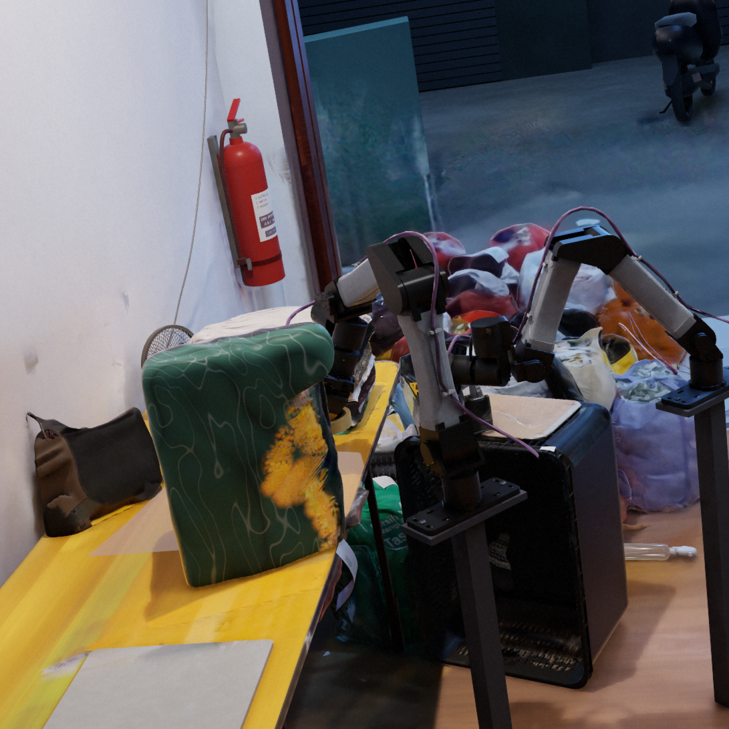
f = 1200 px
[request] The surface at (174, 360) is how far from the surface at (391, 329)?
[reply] Approximately 2.28 metres.
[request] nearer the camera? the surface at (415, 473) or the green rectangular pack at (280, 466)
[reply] Looks like the green rectangular pack at (280, 466).
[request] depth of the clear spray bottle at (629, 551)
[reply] It's roughly 3.15 metres from the lens.
